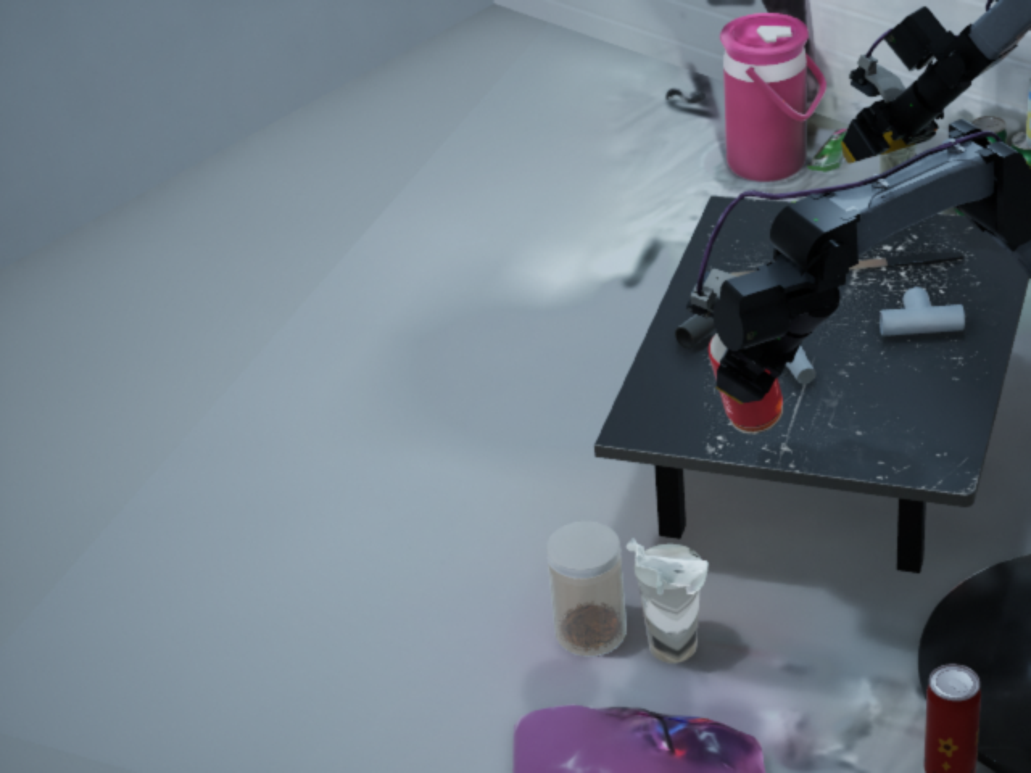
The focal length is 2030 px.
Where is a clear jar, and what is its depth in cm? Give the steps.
Pixel: (601, 607)
Edge pixels: (552, 611), (624, 604)
Size in the image = sqrt((624 - 552)**2 + (611 - 604)**2) = 72 px
Actual size ~ 8.8 cm
Distance = focal length * actual size / size in the image = 2030 * 8.8 / 72 = 248.1 cm
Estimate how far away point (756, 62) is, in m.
3.212
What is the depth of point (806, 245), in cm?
206.5
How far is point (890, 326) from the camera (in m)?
2.585
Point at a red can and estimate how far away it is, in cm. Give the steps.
Pixel: (951, 731)
Edge pixels: (926, 717), (979, 720)
Size in the image = sqrt((979 - 926)**2 + (720 - 717)**2) = 53 px
Actual size ~ 5.6 cm
Distance = focal length * actual size / size in the image = 2030 * 5.6 / 53 = 214.5 cm
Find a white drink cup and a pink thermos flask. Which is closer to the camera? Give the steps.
White drink cup: at (674, 572), depth ~ 238.6 cm
Pink thermos flask: at (759, 90), depth ~ 324.0 cm
Depths: 238.6 < 324.0
Closer: white drink cup
